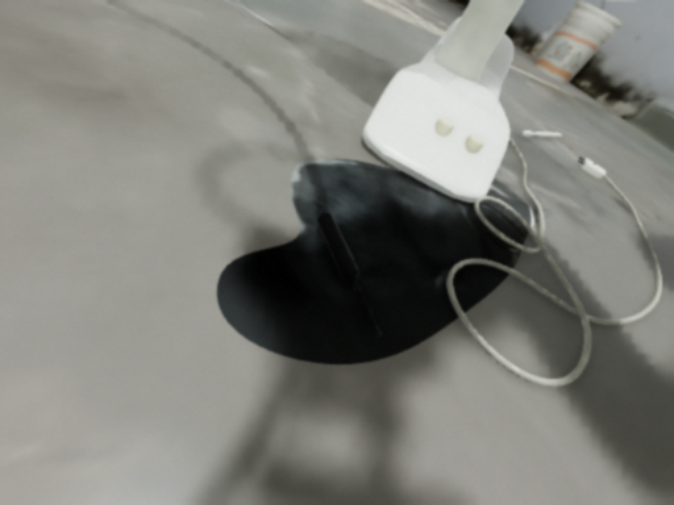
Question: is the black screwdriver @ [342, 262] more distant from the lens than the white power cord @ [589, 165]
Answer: No.

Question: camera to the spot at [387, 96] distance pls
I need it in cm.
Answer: About 31.7 cm.

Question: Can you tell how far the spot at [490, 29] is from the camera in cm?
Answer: About 33.4 cm.

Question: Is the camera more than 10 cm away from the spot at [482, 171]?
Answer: Yes.

